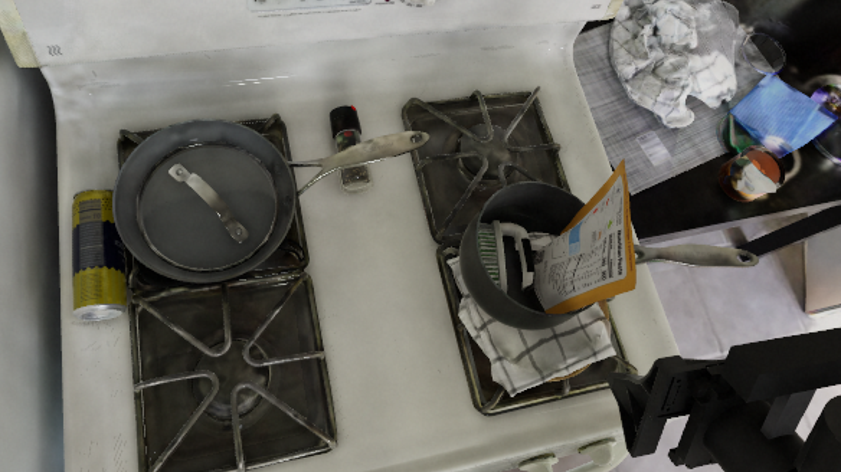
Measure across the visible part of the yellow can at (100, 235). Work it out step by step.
Actual span ~ 15.2 cm
Opposite edges: (100, 188), (100, 319)
Span in pixels = 319 - 188 = 131 px
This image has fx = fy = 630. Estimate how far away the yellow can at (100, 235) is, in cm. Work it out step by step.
Depth = focal length * actual span / span in pixels = 630 * 15.2 / 131 = 73.1 cm
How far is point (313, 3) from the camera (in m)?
0.742
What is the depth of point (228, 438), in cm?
74.2
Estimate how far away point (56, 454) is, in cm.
75.1
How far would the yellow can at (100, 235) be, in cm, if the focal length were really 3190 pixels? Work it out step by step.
Depth = focal length * actual span / span in pixels = 3190 * 15.2 / 131 = 370.1 cm
